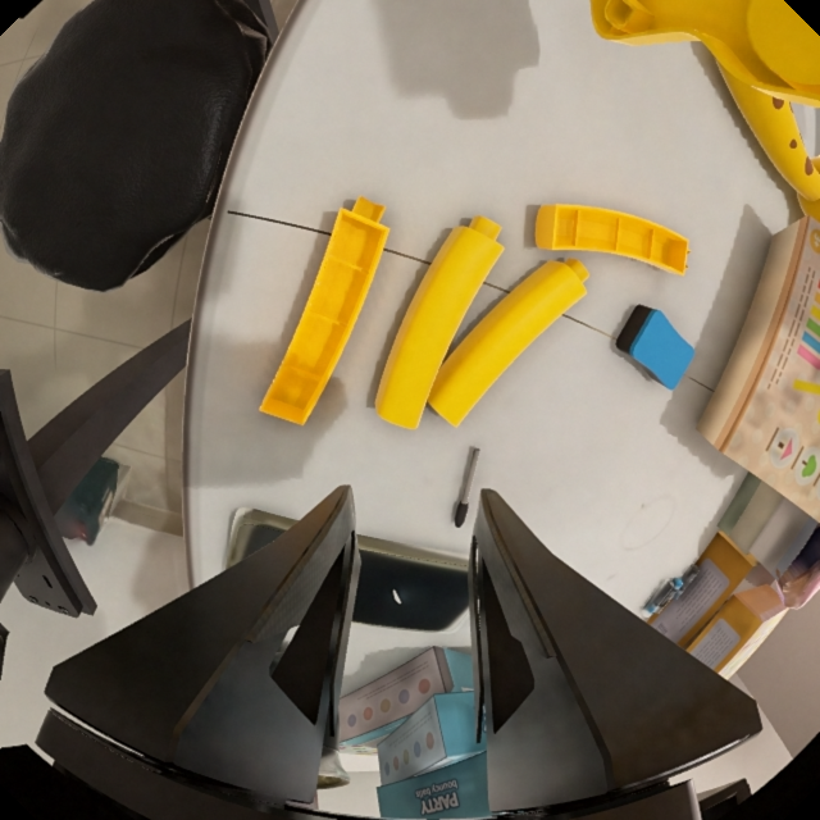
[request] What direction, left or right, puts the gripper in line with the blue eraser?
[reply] Right
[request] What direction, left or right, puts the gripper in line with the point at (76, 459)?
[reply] Left
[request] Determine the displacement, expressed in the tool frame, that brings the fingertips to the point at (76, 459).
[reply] Left by 28.3 cm / down by 7.9 cm / forward by 9.6 cm
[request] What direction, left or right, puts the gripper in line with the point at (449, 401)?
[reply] Right
